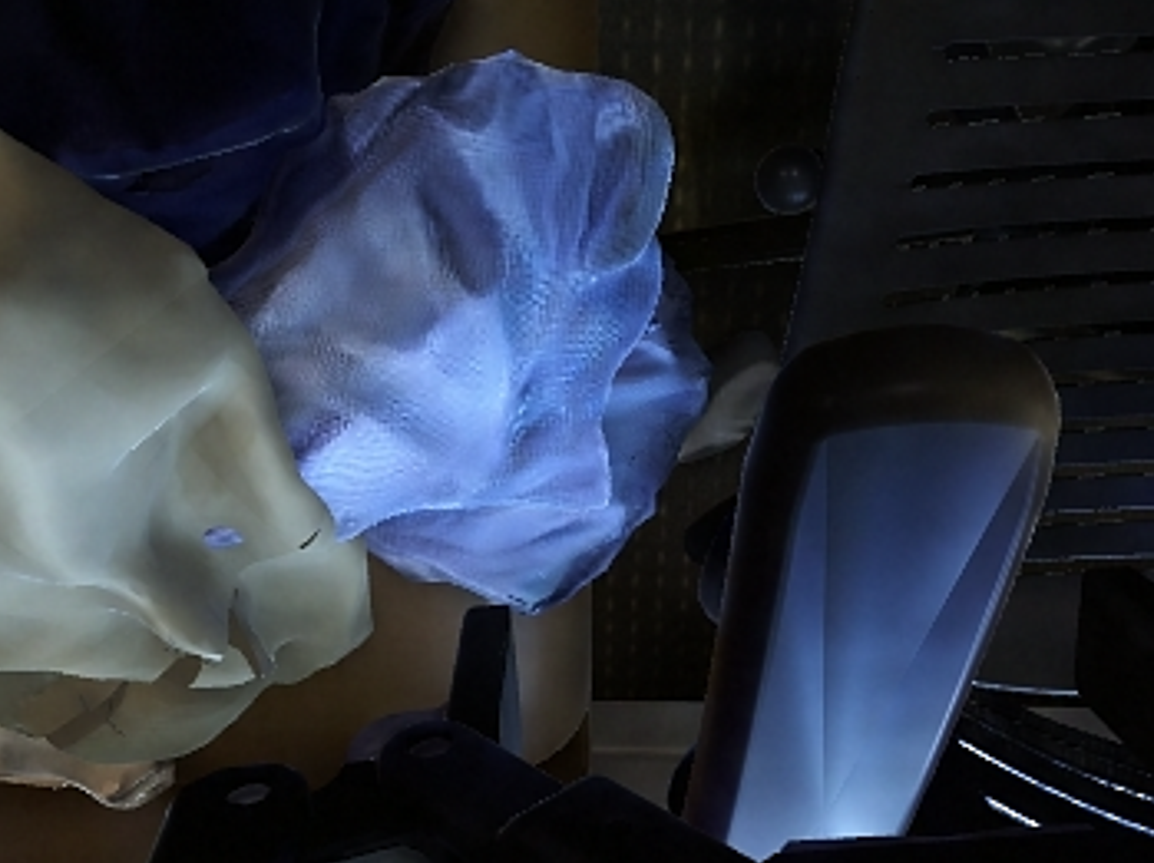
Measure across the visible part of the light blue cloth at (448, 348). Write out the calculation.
True size ≈ 16.3 cm
Opposite edges: (281, 428), (660, 248)
Apparent size = √((660 − 281)² + (428 − 248)²) = 420 px
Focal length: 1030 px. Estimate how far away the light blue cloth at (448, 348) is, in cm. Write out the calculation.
Distance from the camera = focal length × true size / apparent size = 1030 × 16.3 / 420 = 40.0 cm
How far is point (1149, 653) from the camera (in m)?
0.139
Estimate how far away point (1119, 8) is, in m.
0.426
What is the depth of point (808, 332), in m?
0.454
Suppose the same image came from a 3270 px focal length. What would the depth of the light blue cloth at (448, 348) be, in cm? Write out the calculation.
Distance from the camera = focal length × true size / apparent size = 3270 × 16.3 / 420 = 126.9 cm
